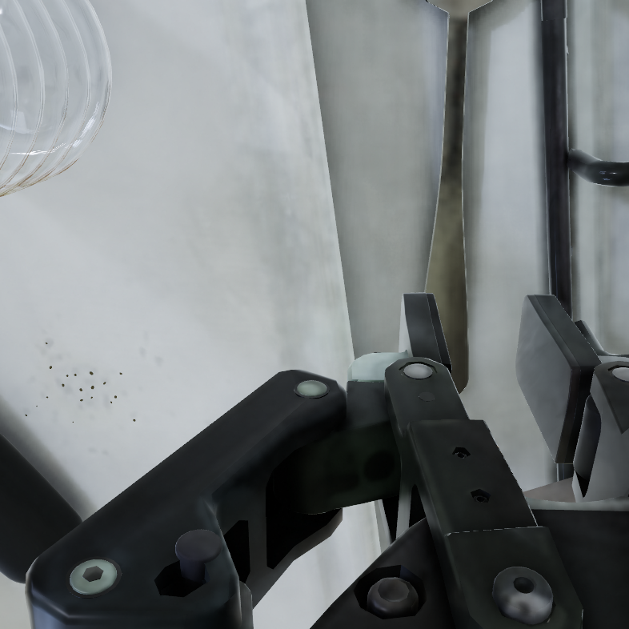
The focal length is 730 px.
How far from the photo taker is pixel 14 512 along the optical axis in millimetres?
228

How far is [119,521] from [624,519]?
0.212 feet

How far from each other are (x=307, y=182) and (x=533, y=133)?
2.97 inches

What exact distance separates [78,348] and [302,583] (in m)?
0.10

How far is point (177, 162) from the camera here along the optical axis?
0.20 metres

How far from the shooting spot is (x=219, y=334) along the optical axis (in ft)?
0.70

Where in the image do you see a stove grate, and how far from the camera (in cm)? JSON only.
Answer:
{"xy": [554, 99], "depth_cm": 21.1}

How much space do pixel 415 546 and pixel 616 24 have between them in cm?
19.7

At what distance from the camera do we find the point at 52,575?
83 mm

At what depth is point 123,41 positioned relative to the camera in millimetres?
186

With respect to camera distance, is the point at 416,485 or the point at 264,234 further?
the point at 264,234

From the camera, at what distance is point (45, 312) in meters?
0.22

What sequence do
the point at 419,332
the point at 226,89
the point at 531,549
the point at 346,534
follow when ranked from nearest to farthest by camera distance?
the point at 531,549
the point at 419,332
the point at 226,89
the point at 346,534

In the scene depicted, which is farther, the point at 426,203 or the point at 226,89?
the point at 426,203

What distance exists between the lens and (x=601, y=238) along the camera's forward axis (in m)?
0.25

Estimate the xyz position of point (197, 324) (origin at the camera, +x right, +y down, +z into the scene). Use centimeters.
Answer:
(-3.4, 0.3, 21.4)

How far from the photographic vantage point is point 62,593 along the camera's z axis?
0.08 m

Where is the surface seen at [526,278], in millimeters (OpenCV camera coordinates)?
(69, -12, 236)
